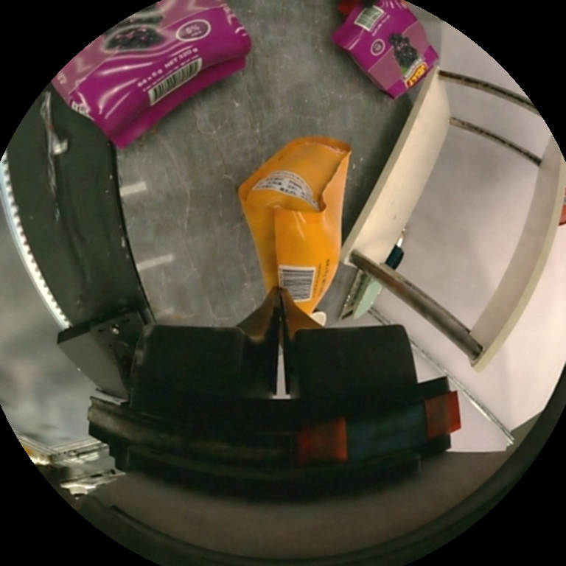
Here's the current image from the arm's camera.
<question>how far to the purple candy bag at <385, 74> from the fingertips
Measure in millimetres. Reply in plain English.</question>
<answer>Measured from the fingertips, the purple candy bag at <385, 74> is 333 mm away.</answer>
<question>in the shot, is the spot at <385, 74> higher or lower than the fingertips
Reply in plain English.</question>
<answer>In the shot, the spot at <385, 74> appears higher than the fingertips.</answer>
